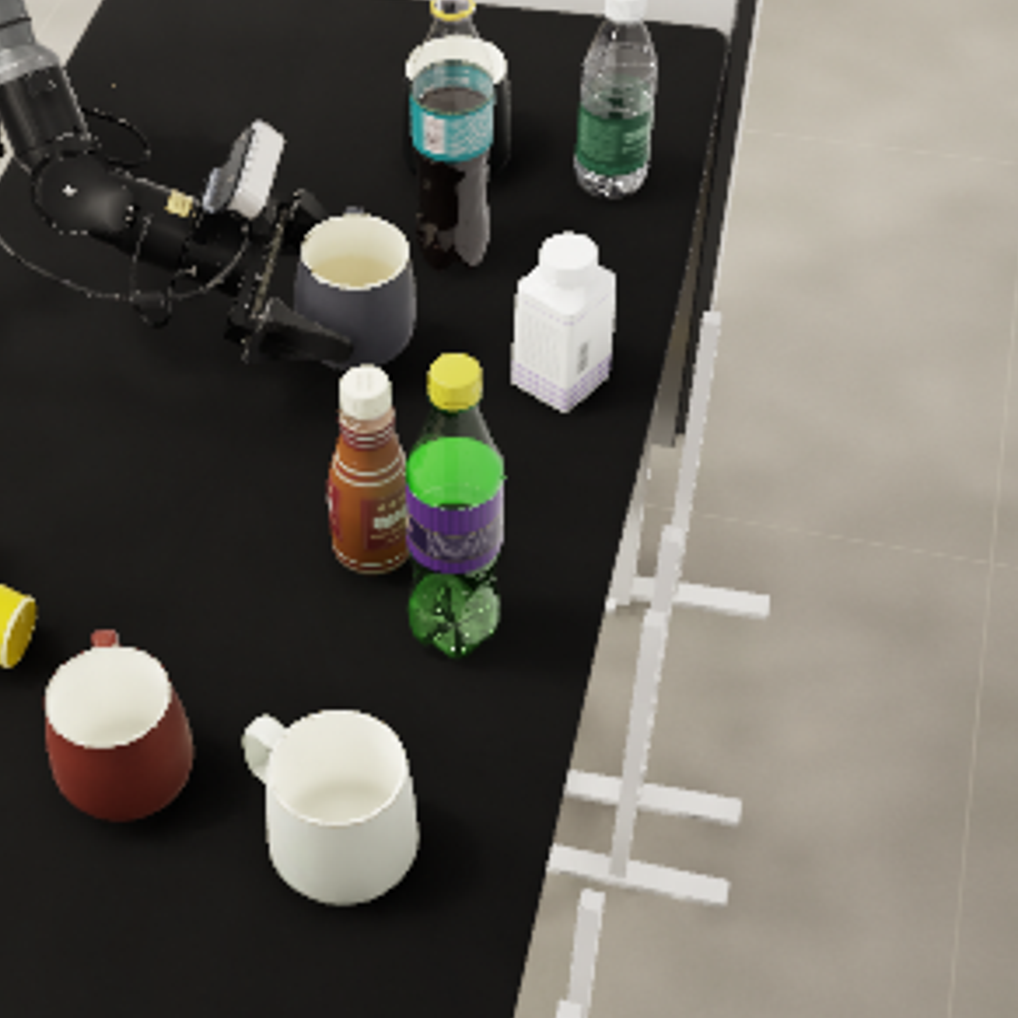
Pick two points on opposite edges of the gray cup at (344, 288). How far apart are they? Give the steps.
Actual span ≈ 8.8 cm
Opposite edges: (293, 295), (412, 281)
Apparent span = √((412 − 293)² + (295 − 281)²) = 120 px
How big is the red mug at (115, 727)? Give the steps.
Actual span ≈ 12.7 cm
Opposite edges: (91, 633), (138, 818)
Apparent span = √((138 − 91)² + (818 − 633)²) = 191 px
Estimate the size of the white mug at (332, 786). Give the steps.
Actual span ≈ 11.9 cm
Opposite edges: (316, 713), (358, 902)
Apparent span = √((358 − 316)² + (902 − 713)²) = 194 px
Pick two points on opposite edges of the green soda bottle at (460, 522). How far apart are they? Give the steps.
Actual span ≈ 6.1 cm
Opposite edges: (405, 522), (502, 522)
Apparent span = 502 − 405 = 97 px
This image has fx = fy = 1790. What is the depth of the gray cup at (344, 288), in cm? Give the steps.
Distance from the camera = focal length × actual span / apparent span = 1790 × 8.8 / 120 = 131.3 cm
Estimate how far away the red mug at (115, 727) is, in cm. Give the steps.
Distance from the camera = focal length × actual span / apparent span = 1790 × 12.7 / 191 = 119.0 cm
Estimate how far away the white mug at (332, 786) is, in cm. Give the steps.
Distance from the camera = focal length × actual span / apparent span = 1790 × 11.9 / 194 = 109.8 cm
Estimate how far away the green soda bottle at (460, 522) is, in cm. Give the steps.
Distance from the camera = focal length × actual span / apparent span = 1790 × 6.1 / 97 = 112.6 cm
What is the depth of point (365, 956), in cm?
109.2
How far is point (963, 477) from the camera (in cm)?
229.6
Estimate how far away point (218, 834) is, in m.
1.151
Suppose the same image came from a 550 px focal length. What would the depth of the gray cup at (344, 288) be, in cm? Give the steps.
Distance from the camera = focal length × actual span / apparent span = 550 × 8.8 / 120 = 40.3 cm
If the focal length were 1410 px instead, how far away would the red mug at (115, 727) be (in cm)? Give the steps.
Distance from the camera = focal length × actual span / apparent span = 1410 × 12.7 / 191 = 93.8 cm
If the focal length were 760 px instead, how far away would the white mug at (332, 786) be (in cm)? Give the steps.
Distance from the camera = focal length × actual span / apparent span = 760 × 11.9 / 194 = 46.6 cm
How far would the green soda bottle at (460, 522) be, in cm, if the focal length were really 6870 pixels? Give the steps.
Distance from the camera = focal length × actual span / apparent span = 6870 × 6.1 / 97 = 432.0 cm
